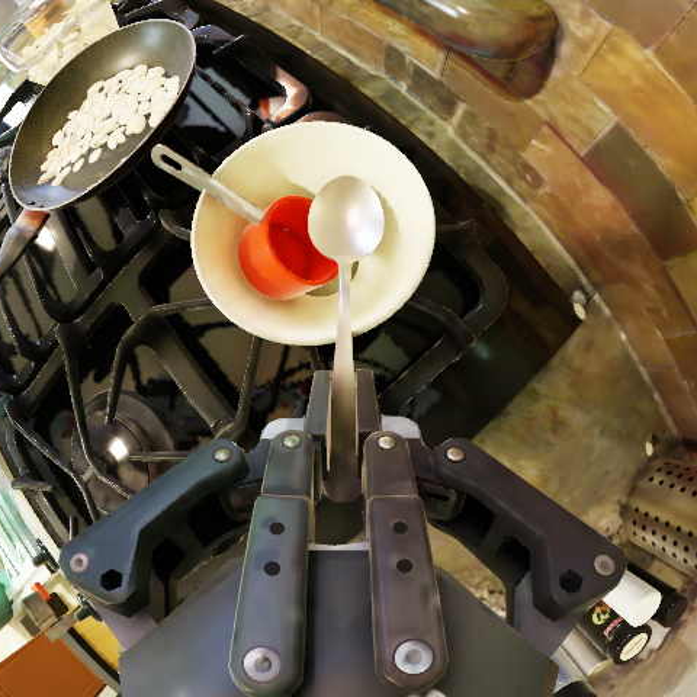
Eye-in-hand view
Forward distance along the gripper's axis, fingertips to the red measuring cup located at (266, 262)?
2.2 inches
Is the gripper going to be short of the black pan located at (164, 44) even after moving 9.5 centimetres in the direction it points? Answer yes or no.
yes
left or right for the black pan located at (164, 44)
left
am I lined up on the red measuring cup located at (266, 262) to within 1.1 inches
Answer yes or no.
no
